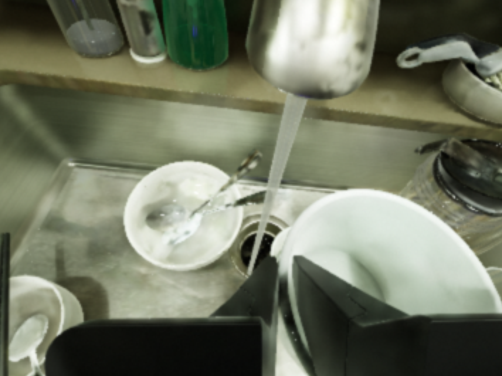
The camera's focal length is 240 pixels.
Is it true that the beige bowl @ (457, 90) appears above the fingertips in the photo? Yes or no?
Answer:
Yes.
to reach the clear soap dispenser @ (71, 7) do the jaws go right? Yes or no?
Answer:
No.
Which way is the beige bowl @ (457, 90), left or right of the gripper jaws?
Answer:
right
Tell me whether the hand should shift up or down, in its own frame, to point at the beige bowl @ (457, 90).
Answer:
up
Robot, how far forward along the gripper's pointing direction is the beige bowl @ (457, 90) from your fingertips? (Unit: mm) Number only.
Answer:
233
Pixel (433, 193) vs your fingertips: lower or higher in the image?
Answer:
Higher.
